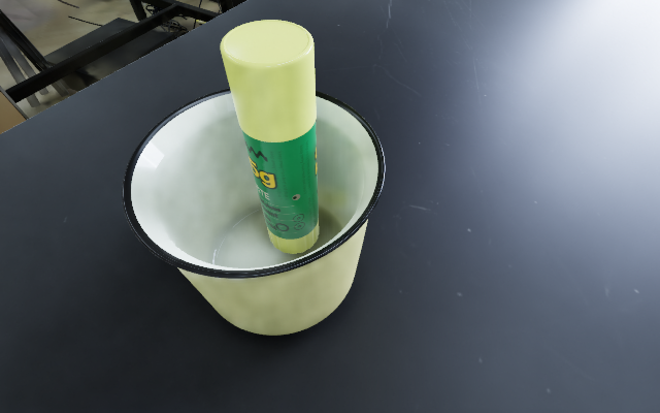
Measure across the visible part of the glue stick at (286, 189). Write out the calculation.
Actual span ≈ 2.8 cm
Endpoints: (257, 192), (317, 186)
Span in the image = √((317 − 257)² + (192 − 186)²) = 60 px
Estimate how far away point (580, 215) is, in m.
0.22
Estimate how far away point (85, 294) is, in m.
0.18
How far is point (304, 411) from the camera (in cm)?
15.0
